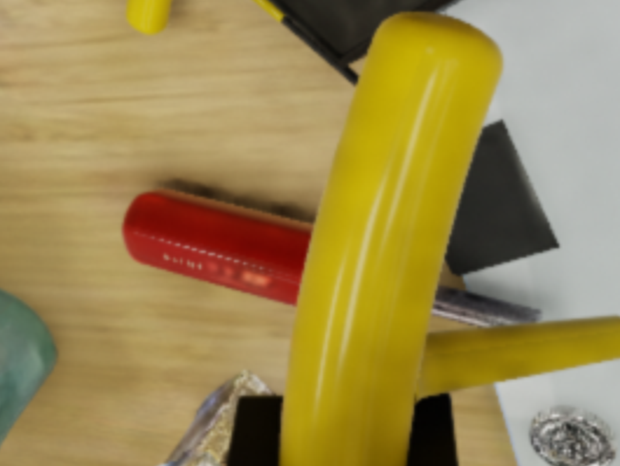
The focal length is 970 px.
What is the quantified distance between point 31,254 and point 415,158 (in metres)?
0.363

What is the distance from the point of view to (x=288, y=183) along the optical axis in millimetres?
349

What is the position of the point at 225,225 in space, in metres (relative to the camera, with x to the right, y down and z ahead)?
(-0.030, -0.003, 0.346)

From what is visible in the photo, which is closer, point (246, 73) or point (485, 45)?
point (485, 45)

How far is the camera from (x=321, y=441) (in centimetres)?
10.5

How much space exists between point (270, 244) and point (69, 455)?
0.245 metres

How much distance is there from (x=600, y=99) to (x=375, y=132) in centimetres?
19.8

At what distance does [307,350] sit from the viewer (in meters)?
0.103

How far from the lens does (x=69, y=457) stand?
1.726ft

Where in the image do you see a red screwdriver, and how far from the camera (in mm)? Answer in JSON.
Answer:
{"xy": [164, 237], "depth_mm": 350}

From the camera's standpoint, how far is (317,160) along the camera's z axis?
1.107ft

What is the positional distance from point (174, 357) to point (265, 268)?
0.118 meters

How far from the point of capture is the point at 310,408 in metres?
0.104

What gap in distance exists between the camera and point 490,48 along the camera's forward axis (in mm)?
96

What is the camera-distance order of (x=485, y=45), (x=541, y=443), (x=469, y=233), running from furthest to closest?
(x=541, y=443)
(x=469, y=233)
(x=485, y=45)

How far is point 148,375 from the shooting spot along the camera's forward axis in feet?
1.488

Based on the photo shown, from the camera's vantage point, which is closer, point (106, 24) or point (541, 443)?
point (106, 24)

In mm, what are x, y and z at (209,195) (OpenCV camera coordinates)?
(-38, -14, 368)
